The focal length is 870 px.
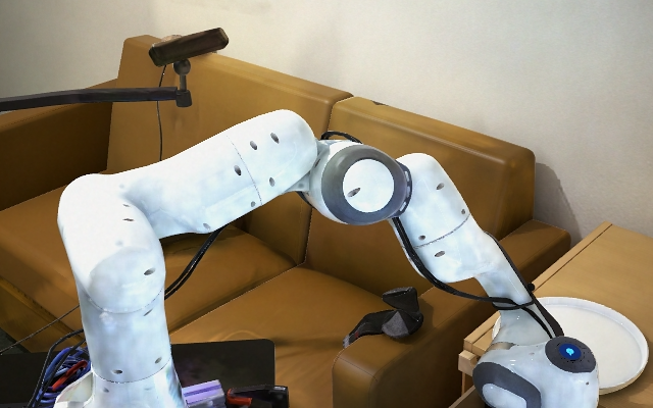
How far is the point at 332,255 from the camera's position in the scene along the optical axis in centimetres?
227.5

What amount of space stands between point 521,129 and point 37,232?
55.58 inches

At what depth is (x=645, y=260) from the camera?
1762 millimetres

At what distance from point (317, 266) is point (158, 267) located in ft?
4.267

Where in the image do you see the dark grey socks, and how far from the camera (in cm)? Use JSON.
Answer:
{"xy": [374, 323], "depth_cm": 166.2}

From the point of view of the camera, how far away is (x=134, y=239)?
1.023 m

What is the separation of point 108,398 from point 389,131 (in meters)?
1.138

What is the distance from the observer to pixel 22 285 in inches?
99.40

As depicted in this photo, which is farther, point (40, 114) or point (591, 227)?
point (40, 114)

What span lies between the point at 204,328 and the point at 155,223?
3.155 ft

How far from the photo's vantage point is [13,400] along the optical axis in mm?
1456

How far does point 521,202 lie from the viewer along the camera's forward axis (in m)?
1.976

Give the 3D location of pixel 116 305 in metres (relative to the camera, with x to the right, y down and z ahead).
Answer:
(-0.247, 0.120, 1.020)

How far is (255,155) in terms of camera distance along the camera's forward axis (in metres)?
1.101

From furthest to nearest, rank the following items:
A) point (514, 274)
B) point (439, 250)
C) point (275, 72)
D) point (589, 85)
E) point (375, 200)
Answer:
point (275, 72)
point (589, 85)
point (514, 274)
point (439, 250)
point (375, 200)

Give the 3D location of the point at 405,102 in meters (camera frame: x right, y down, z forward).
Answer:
(0.203, -0.261, 2.227)

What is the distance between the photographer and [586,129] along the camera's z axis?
6.229ft

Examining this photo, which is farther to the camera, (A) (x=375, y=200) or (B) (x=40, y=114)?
(B) (x=40, y=114)
